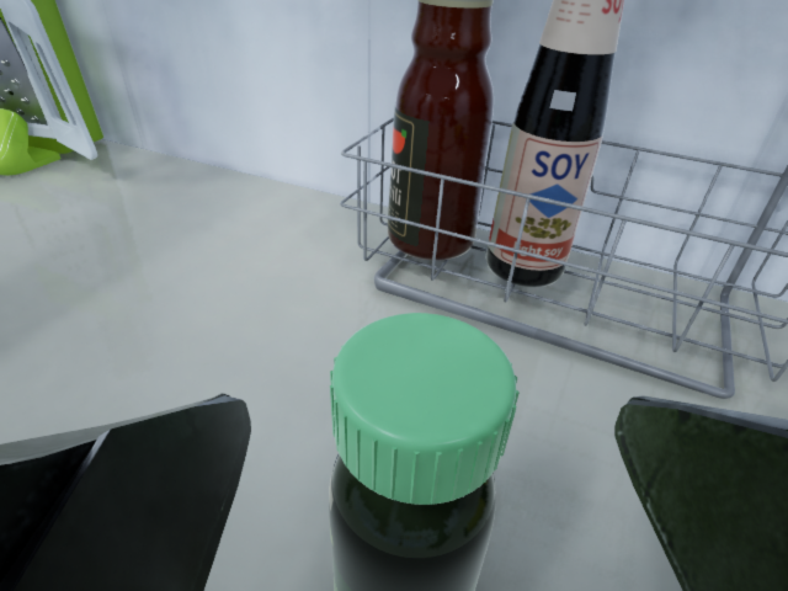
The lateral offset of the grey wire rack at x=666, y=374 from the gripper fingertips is 13.6 centimetres right.
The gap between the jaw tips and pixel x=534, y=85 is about 18.8 centimetres.
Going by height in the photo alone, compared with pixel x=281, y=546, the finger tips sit higher.
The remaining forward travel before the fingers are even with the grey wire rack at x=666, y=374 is 11.0 centimetres.
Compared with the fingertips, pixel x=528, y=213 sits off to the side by 6.4 centimetres right.
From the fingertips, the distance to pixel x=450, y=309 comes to 19.3 centimetres.
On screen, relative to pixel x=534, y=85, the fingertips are lower.
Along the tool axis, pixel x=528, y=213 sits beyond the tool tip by 16.5 centimetres.
